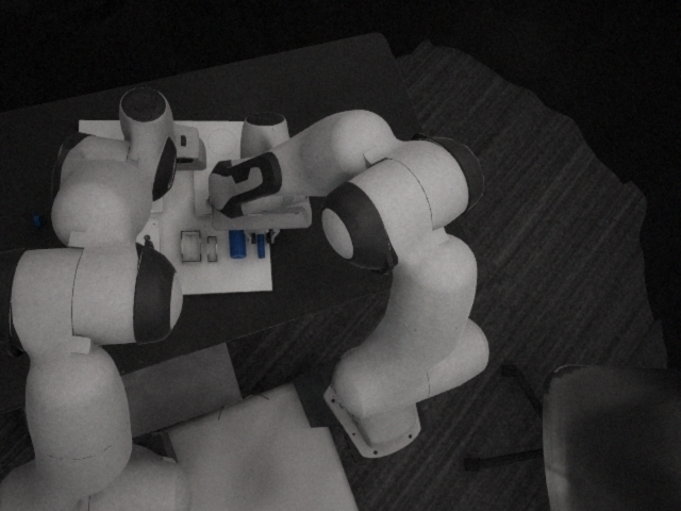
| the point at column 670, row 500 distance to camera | 1.72 metres. |
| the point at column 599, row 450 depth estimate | 1.72 metres. |
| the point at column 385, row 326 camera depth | 0.91 metres. |
